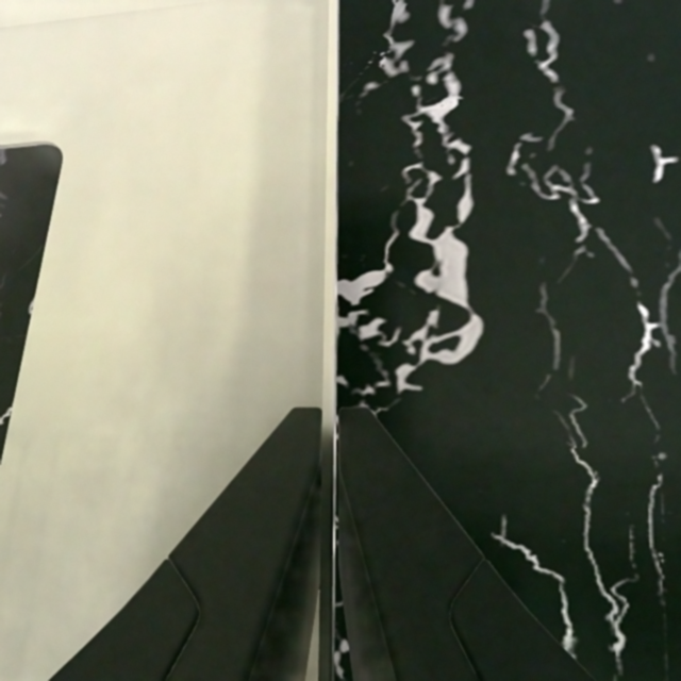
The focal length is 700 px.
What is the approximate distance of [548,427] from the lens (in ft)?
0.680

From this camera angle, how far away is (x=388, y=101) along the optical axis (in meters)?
0.276

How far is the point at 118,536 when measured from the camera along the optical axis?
0.141 m

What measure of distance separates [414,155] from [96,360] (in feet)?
0.499

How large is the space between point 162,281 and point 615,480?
0.136 m

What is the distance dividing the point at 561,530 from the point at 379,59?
199 mm

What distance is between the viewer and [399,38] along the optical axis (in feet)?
0.958

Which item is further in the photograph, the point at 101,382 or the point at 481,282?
the point at 481,282

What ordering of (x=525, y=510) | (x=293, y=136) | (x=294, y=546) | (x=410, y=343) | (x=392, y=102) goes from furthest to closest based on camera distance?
(x=392, y=102)
(x=410, y=343)
(x=525, y=510)
(x=293, y=136)
(x=294, y=546)

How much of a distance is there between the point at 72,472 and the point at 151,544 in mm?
25

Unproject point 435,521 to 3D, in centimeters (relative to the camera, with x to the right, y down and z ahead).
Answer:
(0.9, 1.7, 6.7)

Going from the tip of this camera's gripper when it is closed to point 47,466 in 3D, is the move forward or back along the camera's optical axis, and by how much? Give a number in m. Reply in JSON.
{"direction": "forward", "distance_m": 0.053}

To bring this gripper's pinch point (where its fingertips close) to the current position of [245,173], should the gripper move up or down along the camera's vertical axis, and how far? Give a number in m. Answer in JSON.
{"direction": "up", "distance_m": 0.055}

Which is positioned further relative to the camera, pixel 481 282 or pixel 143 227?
pixel 481 282

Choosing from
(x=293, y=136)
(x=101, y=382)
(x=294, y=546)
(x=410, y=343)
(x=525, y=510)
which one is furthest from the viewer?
(x=410, y=343)

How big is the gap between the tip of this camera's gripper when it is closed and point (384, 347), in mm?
132

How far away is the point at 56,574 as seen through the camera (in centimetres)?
14.0

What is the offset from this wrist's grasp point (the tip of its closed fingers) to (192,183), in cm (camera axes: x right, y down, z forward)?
(-3.5, -5.3, 7.9)

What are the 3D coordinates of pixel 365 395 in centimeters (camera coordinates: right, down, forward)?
(0.8, 1.7, 22.0)

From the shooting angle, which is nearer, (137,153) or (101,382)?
(101,382)

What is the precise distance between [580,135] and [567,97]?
2.0cm

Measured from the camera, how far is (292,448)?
0.265 ft

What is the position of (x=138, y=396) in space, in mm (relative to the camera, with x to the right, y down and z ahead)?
(-45, 12, 153)

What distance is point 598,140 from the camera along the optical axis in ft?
0.829

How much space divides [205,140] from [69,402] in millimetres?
75

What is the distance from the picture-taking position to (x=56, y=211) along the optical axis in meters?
0.178

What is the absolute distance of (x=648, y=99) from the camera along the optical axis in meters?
0.258
